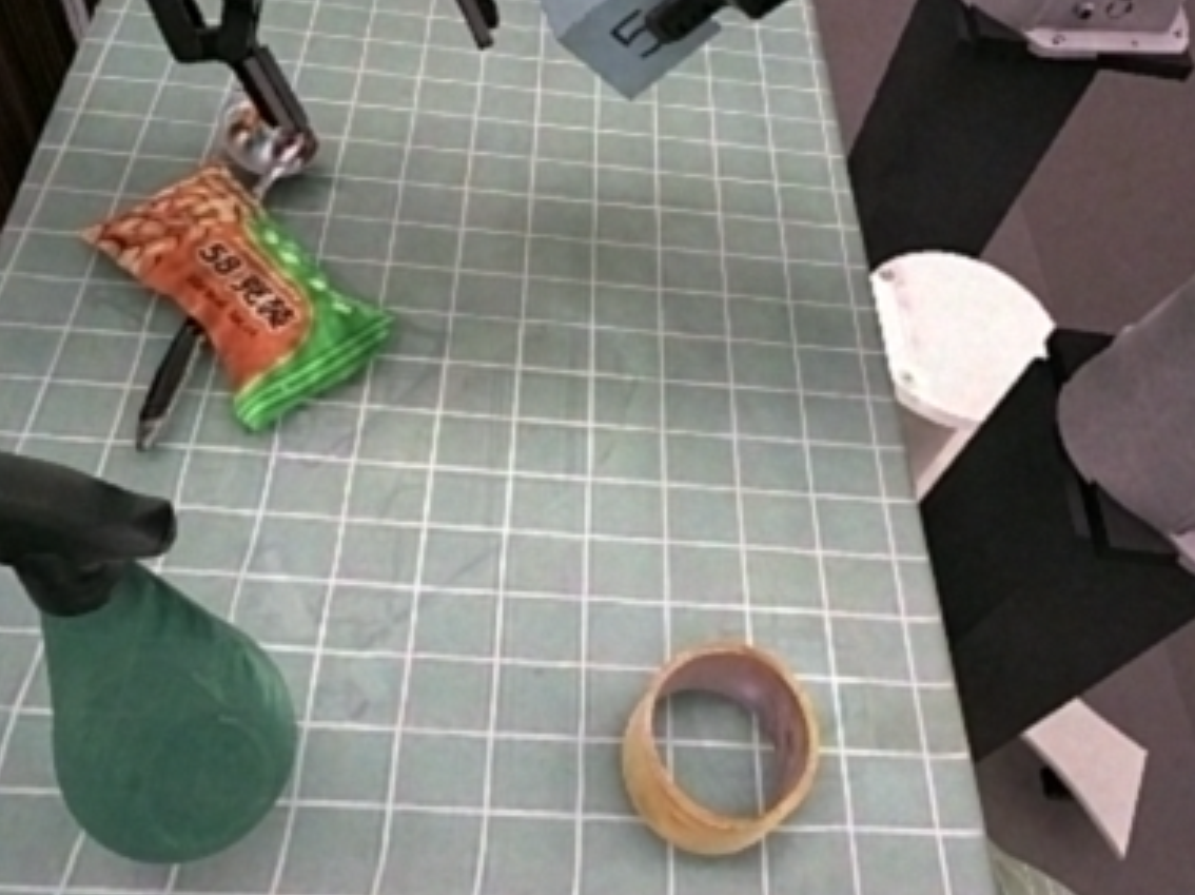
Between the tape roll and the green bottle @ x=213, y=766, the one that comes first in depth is the green bottle.
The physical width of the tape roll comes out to 103 mm.
